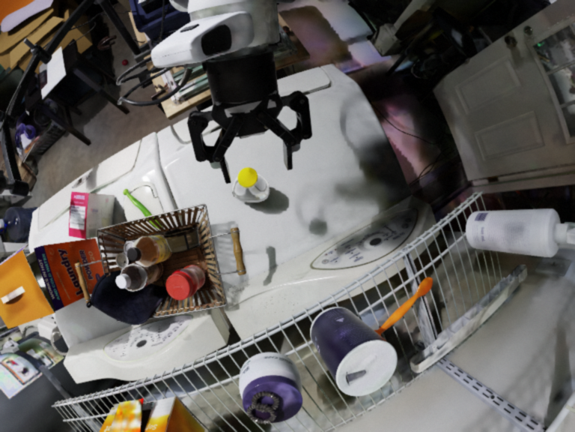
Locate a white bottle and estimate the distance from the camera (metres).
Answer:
[546,232], 0.231 metres

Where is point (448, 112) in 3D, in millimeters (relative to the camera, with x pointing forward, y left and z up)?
(1527, -1237, 793)

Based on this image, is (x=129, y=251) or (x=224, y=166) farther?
(x=129, y=251)

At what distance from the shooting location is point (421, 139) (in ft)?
5.717

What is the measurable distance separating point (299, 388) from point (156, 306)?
1.419 ft

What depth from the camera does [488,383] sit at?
301 mm

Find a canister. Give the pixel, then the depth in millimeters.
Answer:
(357, 375), 252 millimeters

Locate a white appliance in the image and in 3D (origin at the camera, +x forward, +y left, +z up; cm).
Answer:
(99, 176), at (65.8, 62.8, 13.1)

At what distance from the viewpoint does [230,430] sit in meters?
0.525

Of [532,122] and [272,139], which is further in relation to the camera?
[532,122]

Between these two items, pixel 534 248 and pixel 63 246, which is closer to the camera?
pixel 534 248

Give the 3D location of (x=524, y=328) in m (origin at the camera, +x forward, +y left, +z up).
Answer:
(0.343, -0.545, -0.259)

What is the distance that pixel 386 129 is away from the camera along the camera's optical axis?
5.591 ft

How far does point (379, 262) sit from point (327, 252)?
14.8 centimetres

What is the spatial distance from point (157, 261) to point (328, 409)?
560 millimetres

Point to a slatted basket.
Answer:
(168, 266)

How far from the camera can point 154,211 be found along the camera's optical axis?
0.638 meters

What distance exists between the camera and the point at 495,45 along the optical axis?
0.857m

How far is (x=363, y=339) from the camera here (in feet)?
0.869

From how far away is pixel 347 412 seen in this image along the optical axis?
45.0 centimetres

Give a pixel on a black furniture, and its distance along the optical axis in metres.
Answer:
[70,61], 0.800 metres

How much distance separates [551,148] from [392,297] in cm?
130.0
